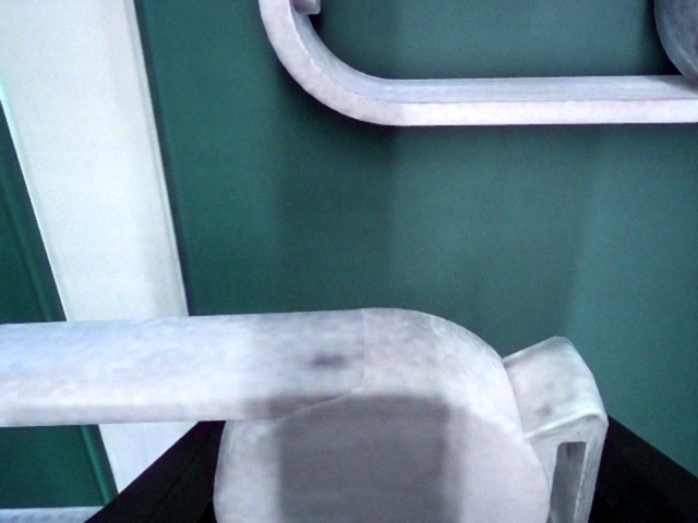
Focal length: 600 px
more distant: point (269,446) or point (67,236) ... Point (67,236).
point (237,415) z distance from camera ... 8.5 cm.
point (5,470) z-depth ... 22.9 cm.
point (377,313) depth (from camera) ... 9.8 cm.
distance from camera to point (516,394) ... 9.3 cm.
